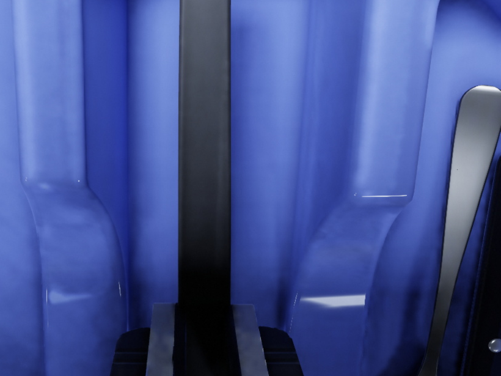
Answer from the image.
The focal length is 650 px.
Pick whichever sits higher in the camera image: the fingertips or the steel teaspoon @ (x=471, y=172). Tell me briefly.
In the camera image, the steel teaspoon @ (x=471, y=172) appears higher than the fingertips.
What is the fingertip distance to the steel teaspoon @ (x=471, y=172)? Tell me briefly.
Roughly 8.6 centimetres.
